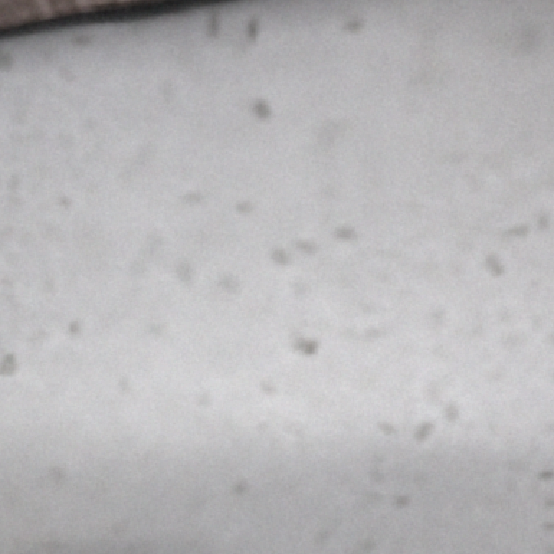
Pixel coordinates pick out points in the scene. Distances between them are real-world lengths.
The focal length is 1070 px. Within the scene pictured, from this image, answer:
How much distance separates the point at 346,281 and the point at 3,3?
0.188 ft

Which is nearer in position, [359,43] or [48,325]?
[359,43]

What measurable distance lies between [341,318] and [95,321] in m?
0.036

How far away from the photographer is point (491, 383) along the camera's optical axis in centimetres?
15.2

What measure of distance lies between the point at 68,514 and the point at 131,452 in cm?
1.7

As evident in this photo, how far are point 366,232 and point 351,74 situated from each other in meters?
0.021

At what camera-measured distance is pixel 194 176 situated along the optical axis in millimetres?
146

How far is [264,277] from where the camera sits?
151mm

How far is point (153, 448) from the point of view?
0.163 m

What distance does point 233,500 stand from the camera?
0.542 feet

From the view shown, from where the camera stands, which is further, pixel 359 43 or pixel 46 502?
pixel 46 502

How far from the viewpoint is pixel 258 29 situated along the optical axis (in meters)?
0.138

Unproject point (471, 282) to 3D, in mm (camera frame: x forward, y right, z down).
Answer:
(147, 27, 1)

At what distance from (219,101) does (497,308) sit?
0.154 feet

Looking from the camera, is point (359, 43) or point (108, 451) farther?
point (108, 451)

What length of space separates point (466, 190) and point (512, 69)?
16 millimetres

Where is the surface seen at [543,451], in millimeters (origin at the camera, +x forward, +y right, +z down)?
(155, 39, 25)

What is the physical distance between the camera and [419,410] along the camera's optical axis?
0.510 feet

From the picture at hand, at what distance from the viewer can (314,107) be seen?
141 millimetres

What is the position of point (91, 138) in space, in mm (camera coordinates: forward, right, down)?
(146, -25, -19)

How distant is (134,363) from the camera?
158 millimetres
